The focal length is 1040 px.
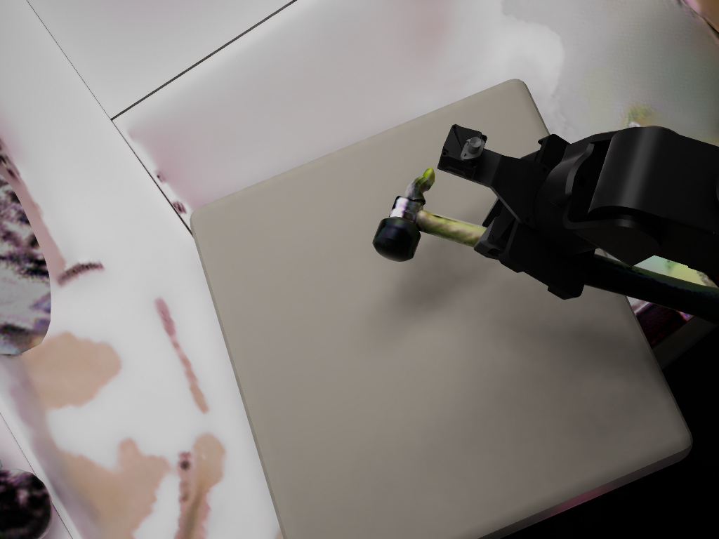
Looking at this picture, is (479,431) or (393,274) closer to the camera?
(479,431)

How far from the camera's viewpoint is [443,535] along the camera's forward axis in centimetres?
79.3

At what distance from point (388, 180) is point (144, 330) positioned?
10.00 inches

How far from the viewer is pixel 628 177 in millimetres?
630

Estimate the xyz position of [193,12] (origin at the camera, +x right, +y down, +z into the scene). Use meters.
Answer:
(-0.167, -0.259, 1.046)

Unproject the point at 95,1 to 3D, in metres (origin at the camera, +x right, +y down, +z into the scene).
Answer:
(-0.271, -0.275, 1.066)

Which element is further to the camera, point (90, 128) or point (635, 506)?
point (635, 506)

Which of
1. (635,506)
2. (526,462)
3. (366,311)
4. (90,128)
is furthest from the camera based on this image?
(635,506)

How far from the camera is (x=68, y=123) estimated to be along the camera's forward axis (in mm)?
1012

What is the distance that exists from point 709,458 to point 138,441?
0.927 meters

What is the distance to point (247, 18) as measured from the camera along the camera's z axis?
1.036m

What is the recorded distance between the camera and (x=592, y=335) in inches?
32.97

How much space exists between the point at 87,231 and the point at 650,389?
0.520 m

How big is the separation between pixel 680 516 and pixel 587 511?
12.8 cm

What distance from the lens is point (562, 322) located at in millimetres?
844

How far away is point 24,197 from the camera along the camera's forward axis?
98.1 cm

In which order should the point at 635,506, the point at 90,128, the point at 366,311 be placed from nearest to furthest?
1. the point at 366,311
2. the point at 90,128
3. the point at 635,506

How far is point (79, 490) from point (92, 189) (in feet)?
0.935

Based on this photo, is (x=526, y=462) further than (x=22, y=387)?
No

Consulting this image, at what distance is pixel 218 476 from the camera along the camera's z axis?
0.865m

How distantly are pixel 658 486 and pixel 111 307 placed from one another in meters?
0.895

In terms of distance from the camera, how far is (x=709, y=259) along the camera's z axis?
644mm

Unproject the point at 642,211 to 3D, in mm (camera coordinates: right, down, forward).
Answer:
(169, -35, 619)
